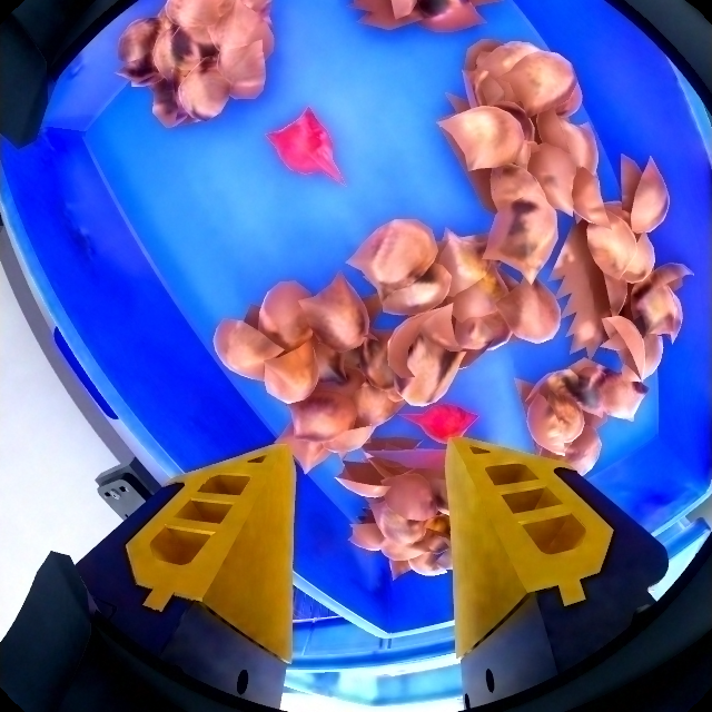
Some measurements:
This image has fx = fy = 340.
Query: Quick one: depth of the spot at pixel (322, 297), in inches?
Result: It's 5.4 in away.
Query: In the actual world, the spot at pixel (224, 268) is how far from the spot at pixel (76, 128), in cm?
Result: Somewhere around 14.7 cm.
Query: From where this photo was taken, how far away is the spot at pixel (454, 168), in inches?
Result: The spot at pixel (454, 168) sits about 5.3 in away.
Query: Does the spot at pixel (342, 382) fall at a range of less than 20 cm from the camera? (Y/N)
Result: Y
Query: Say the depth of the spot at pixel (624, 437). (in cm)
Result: Somewhere near 19.0 cm.
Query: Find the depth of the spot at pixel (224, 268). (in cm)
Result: Roughly 16.2 cm.
